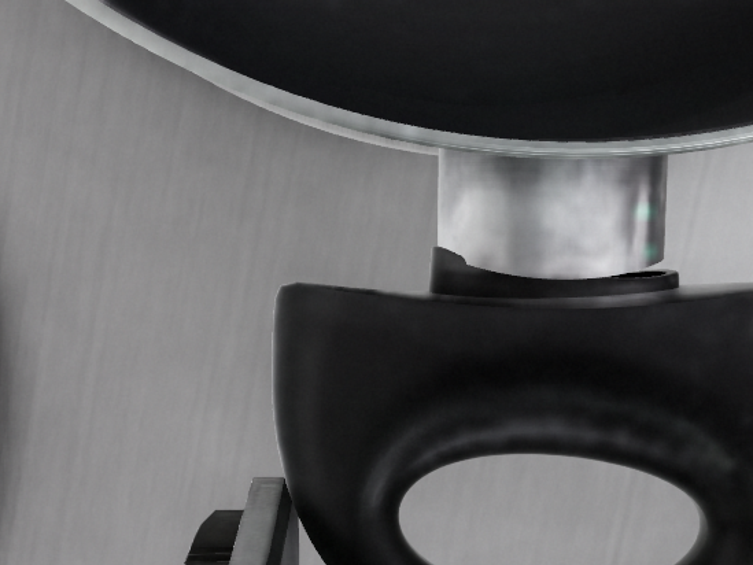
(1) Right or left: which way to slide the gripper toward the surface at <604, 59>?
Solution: Right.
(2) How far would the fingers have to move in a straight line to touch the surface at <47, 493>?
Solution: About 135 millimeters.
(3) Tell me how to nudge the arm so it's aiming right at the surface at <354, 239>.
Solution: 35 millimeters to the left / 27 millimeters up.
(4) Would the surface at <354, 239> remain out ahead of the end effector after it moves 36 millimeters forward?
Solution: Yes.
